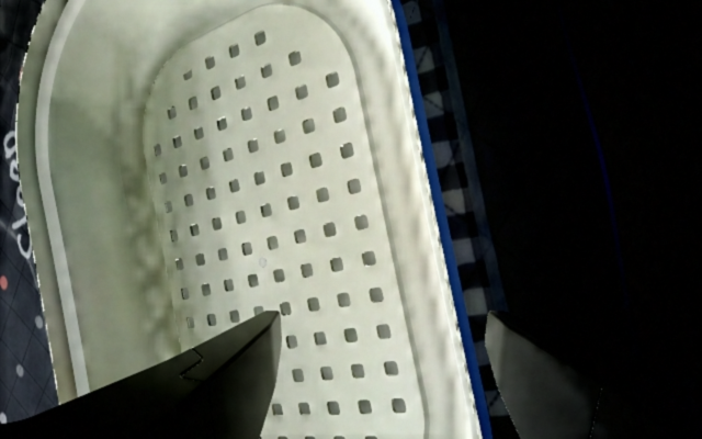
How far from the camera would you say the spot at <580, 244> is, in cm? Roughly is fine. Digits only.

20

How far from the camera would you say the spot at <355, 279> is, in cm? Roughly is fine. Digits only.

23

How far from the camera would you say the spot at <449, 272> is, in cm? Roughly is fine. Digits only.

16

How far from the camera would you say the spot at <349, 79> is, in cm? Roughly is fine. Digits only.

23

How far from the camera would you say the spot at <479, 26> is, in cm? Roughly is fine. Digits only.

21

How far from the camera would you say the spot at <545, 198> is, in cm? Roughly is fine. Digits only.

20

